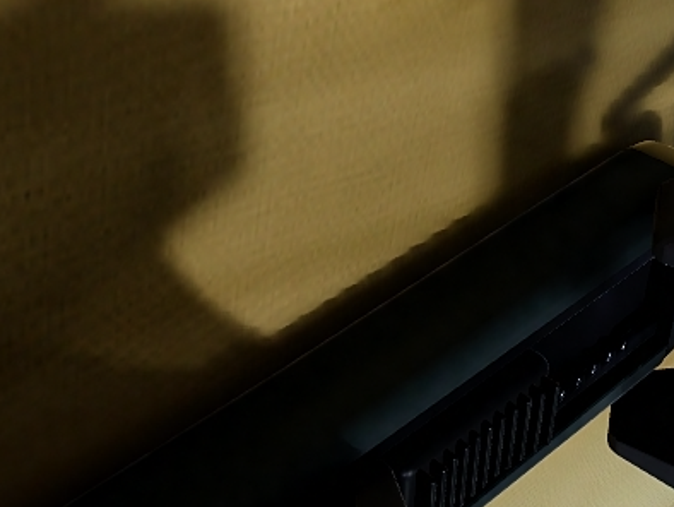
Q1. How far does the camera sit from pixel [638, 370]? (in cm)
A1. Approximately 16.6 centimetres

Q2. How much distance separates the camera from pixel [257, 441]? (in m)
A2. Approximately 0.116 metres

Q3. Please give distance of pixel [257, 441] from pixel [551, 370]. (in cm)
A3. Approximately 5.5 centimetres

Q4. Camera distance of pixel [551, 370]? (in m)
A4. Approximately 0.157 metres

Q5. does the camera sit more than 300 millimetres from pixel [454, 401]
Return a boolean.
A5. False

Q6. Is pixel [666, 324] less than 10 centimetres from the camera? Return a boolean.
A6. False

